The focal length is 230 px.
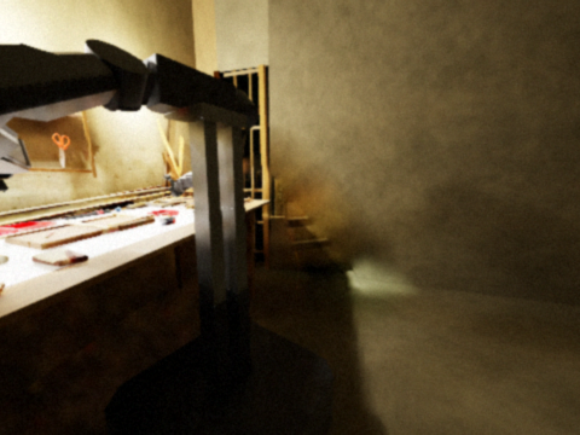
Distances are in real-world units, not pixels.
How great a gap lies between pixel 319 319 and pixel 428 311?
32.59 inches

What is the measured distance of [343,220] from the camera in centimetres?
214.1

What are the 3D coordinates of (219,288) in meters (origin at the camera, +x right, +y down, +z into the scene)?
(-0.213, 0.214, 0.691)

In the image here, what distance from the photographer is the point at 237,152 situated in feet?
2.269

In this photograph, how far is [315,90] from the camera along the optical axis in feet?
6.563

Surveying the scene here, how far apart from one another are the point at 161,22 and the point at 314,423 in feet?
8.819

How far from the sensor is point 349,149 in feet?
6.607

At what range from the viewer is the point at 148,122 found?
1.694 metres

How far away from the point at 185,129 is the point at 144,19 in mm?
788

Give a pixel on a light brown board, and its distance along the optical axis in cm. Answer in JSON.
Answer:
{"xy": [56, 241], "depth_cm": 68.1}

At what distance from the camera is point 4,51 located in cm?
32.4

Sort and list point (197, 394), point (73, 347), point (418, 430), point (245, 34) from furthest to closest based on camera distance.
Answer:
point (245, 34), point (73, 347), point (418, 430), point (197, 394)

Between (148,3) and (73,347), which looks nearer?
(73,347)

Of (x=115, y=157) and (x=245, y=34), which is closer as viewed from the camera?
(x=115, y=157)

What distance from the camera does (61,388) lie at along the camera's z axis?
1056 mm

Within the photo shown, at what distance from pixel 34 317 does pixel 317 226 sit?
1921 millimetres

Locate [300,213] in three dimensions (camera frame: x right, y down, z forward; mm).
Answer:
(109, -49, 2244)

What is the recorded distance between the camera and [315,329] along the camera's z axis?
1480 millimetres
